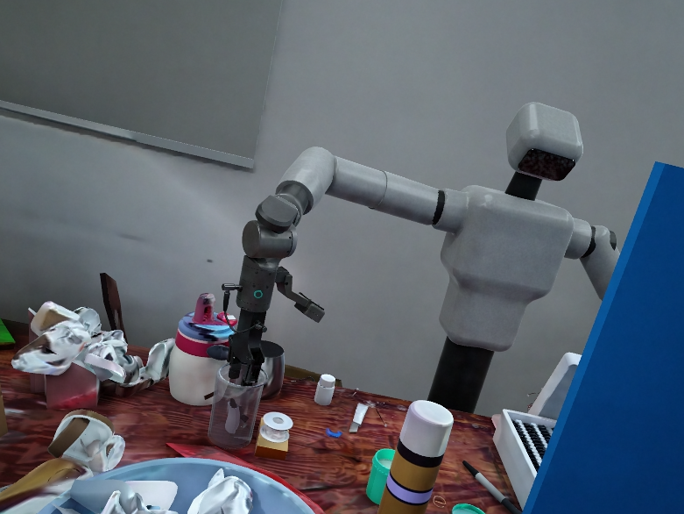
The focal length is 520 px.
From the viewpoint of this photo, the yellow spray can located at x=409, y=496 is 0.702 metres away.
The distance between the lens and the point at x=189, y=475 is 0.688 metres.
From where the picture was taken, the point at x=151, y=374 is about 1.011 metres away.
